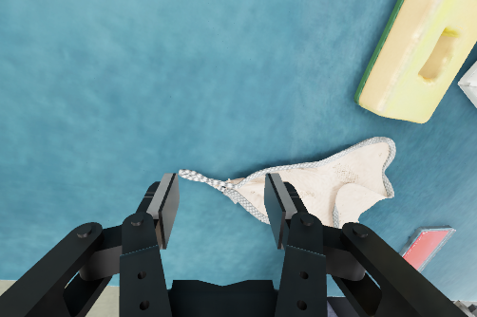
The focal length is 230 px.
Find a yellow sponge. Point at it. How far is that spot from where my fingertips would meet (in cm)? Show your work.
Where the fingertips would meet: at (221, 190), depth ≈ 13.6 cm
Yellow sponge: at (402, 62), depth ≈ 18.8 cm
Ahead = object depth - fingertip depth = 18.8 - 13.6 = 5.2 cm
Right of the fingertips ≈ 14.7 cm
Down from the fingertips ≈ -9.4 cm
Straight-line distance = √(ahead² + right² + down²) = √(5.2² + 14.7² + (-9.4)²) = 18.2 cm
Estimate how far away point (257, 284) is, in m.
0.071
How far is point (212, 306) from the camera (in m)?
0.064
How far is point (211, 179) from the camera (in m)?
0.216
